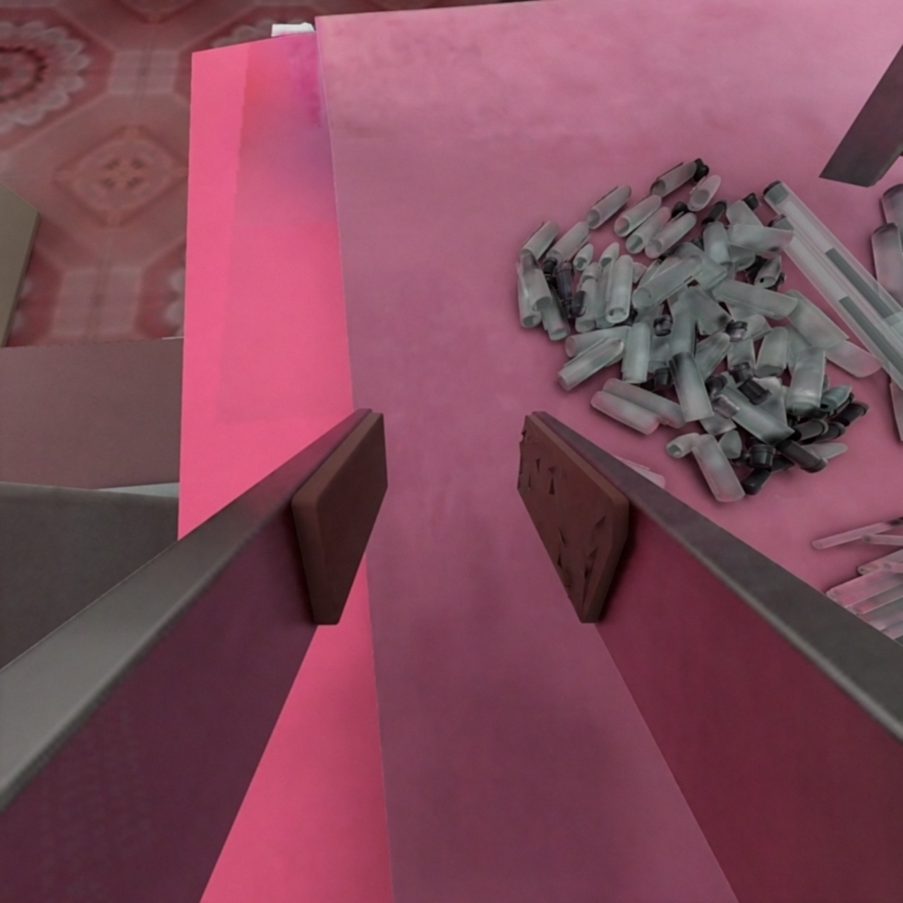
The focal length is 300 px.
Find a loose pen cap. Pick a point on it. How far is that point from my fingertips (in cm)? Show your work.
Where the fingertips would meet: pixel (451, 451), depth ≈ 7.9 cm
Loose pen cap: pixel (636, 373), depth ≈ 15.2 cm
Ahead = object depth - fingertip depth = 15.2 - 7.9 = 7.3 cm
Right of the fingertips ≈ 9.5 cm
Down from the fingertips ≈ -4.0 cm
Straight-line distance = √(ahead² + right² + down²) = √(7.3² + 9.5² + (-4.0)²) = 12.6 cm
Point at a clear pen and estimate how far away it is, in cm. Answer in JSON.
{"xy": [836, 289], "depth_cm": 16.7}
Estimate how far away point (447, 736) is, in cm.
12.4
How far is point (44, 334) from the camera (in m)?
0.731
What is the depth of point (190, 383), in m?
0.160
